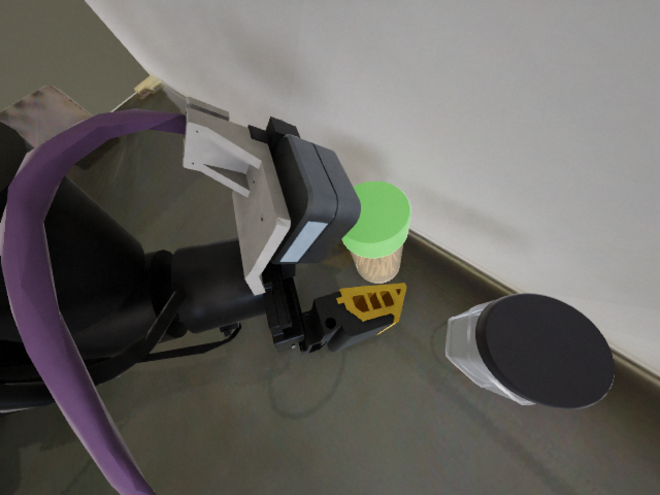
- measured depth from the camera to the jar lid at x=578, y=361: 96mm
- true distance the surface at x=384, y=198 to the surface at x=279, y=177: 69mm
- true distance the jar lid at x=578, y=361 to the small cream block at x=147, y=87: 771mm
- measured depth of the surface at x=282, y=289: 126mm
